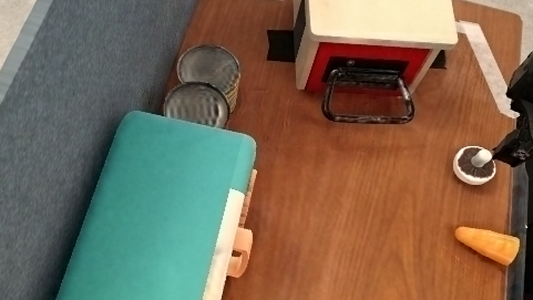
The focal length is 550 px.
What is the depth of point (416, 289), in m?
0.55
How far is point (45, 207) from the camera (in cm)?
35.2
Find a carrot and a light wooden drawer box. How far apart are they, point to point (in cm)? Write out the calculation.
Carrot: at (489, 241), depth ≈ 55.0 cm
Light wooden drawer box: at (352, 9), depth ≈ 54.1 cm
Difference across the image ≈ 26.9 cm
Depth difference = 55.0 - 54.1 = 0.9 cm
Distance = √(difference across the image² + depth difference²) = √(26.9² + 0.9²) = 26.9 cm
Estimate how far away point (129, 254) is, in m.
0.38
